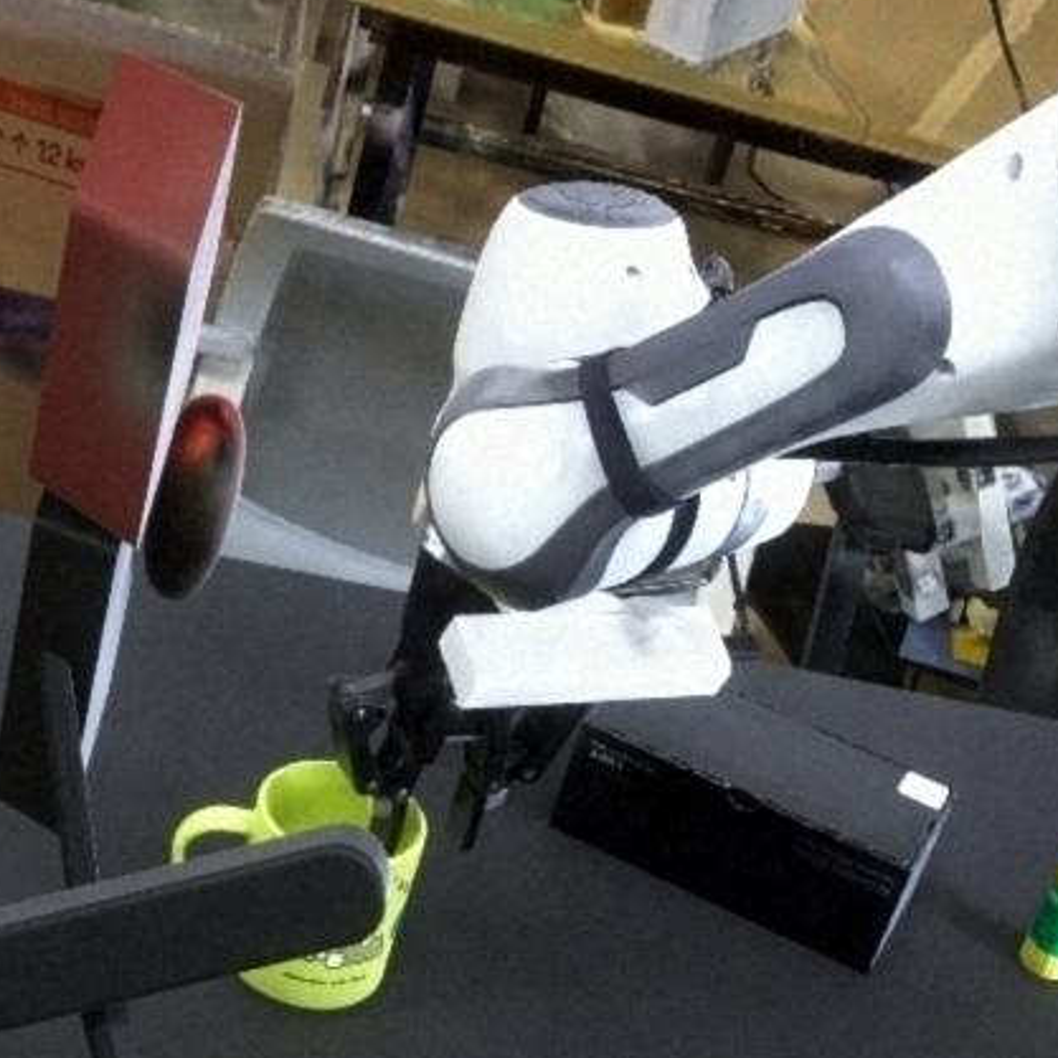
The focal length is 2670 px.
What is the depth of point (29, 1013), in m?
0.750
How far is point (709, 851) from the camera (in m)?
1.493
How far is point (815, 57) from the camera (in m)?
2.573
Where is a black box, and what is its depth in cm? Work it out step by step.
Pixel: (863, 896)
Edges: (581, 727), (915, 884)
Apparent span = √((915 - 581)² + (884 - 727)²) = 369 px
True span ≈ 20.3 cm
Distance from the camera = focal length · true span / apparent span = 2670 · 20.3 / 369 = 146.9 cm
